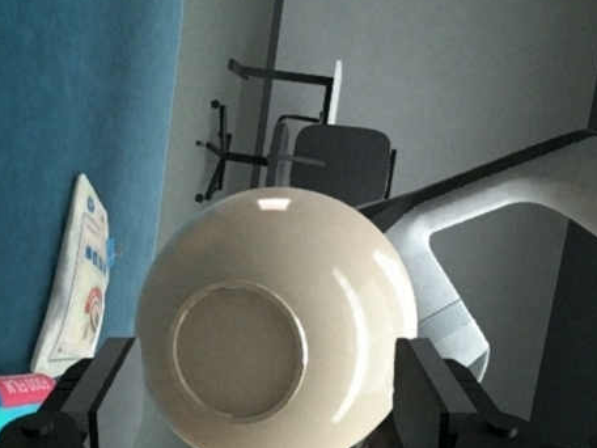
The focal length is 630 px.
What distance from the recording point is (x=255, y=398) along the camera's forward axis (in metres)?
0.217

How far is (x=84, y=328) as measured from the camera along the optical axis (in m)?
0.638

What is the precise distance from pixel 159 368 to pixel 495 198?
0.365 metres

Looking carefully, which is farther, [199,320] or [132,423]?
[199,320]

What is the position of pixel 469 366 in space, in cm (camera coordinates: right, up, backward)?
(13.2, -11.0, -49.8)

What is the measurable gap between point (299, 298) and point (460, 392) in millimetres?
100

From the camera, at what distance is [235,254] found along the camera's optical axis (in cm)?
22.3

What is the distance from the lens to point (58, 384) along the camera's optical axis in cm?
12.8

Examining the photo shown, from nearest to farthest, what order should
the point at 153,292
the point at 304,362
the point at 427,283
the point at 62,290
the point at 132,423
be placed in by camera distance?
the point at 132,423
the point at 304,362
the point at 153,292
the point at 427,283
the point at 62,290

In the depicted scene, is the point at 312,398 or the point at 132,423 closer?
the point at 132,423

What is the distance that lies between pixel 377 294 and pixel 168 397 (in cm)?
8.5

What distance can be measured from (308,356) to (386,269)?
5.2 cm

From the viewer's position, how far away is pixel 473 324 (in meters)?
0.521

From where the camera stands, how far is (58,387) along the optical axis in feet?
0.415

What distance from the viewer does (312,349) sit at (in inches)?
8.43

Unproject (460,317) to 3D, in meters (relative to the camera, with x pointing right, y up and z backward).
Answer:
(0.129, -0.075, -0.513)

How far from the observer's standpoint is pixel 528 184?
0.508 meters
